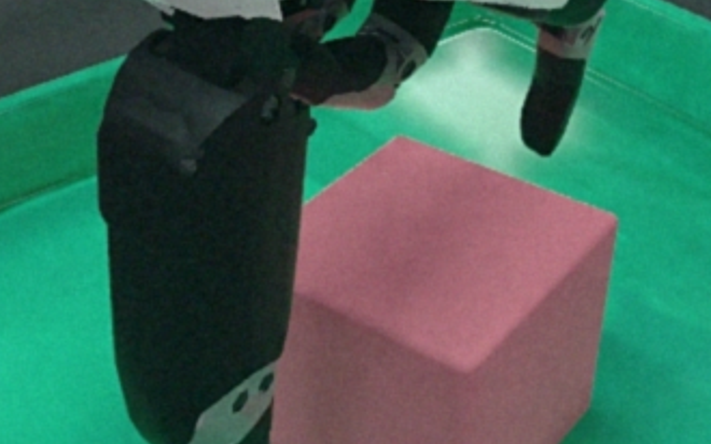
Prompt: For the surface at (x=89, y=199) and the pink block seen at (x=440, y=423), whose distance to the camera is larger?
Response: the surface at (x=89, y=199)

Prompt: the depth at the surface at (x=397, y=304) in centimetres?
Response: approximately 20.8 cm

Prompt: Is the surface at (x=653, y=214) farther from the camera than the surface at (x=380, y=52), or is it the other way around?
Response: the surface at (x=653, y=214)

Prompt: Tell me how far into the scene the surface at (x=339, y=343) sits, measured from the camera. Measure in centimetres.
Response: approximately 21.5 cm

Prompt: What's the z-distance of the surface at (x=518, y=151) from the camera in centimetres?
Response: approximately 36.0 cm

